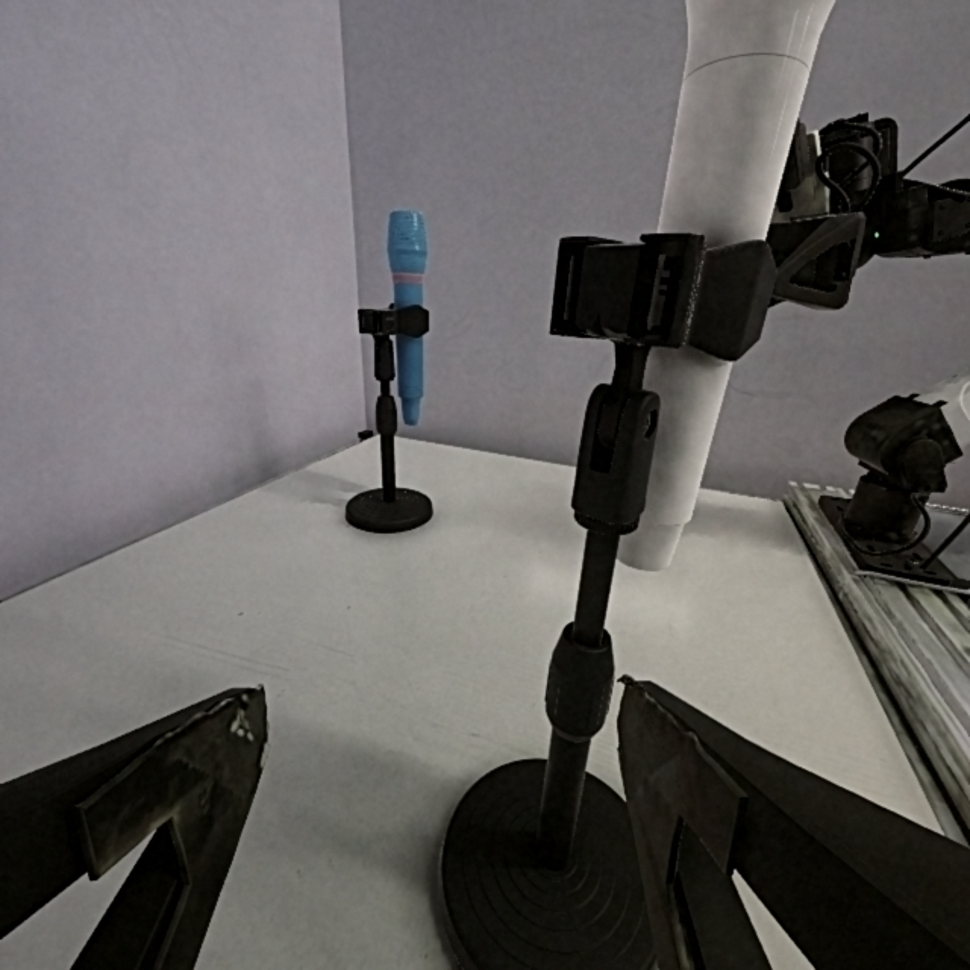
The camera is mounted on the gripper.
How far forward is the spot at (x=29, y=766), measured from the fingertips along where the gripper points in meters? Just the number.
0.161
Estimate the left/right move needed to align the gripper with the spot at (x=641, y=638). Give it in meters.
0.143 right
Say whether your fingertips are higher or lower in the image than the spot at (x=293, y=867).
higher
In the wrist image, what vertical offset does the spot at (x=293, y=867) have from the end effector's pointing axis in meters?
0.186 down
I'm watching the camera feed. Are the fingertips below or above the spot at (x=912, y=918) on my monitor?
above
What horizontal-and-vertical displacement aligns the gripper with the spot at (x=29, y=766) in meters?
0.262 left, 0.171 down
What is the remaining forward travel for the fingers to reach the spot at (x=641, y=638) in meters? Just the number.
0.294
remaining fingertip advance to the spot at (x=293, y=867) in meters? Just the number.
0.114
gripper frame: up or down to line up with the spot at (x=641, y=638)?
down
